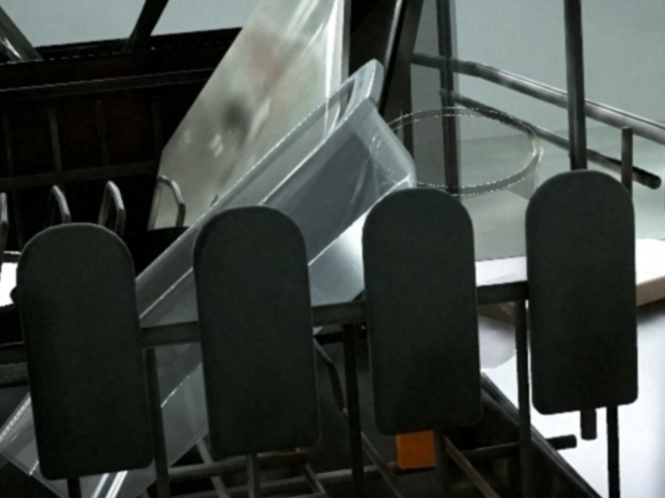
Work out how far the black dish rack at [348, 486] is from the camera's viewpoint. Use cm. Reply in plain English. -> Around 58.1 cm.
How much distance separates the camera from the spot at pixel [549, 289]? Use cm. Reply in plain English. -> Approximately 38.0 cm.
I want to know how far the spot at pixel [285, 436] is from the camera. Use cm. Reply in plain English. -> Close to 37.7 cm.
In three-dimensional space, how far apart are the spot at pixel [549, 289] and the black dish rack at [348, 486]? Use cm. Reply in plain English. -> Looks like 22.1 cm.
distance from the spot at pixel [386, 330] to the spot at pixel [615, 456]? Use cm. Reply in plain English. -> 8.1 cm
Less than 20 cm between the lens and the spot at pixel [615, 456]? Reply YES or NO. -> NO
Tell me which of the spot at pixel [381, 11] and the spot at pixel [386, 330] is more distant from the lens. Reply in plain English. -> The spot at pixel [381, 11], it's more distant.
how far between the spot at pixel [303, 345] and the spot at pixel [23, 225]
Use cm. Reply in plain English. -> Around 41.4 cm.
